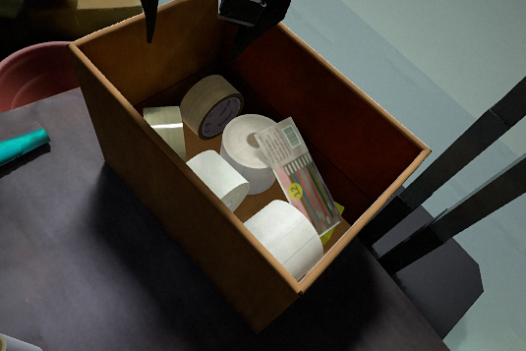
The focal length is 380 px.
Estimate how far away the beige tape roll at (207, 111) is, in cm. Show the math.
Actual size ≈ 9.3 cm
Edge pixels: (189, 127), (231, 85)
Size in the image = √((231 - 189)² + (127 - 85)²) = 59 px
Distance = focal length × actual size / size in the image = 380 × 9.3 / 59 = 59.9 cm
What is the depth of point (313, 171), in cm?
56.1
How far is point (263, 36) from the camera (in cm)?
51.1
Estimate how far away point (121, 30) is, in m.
0.425
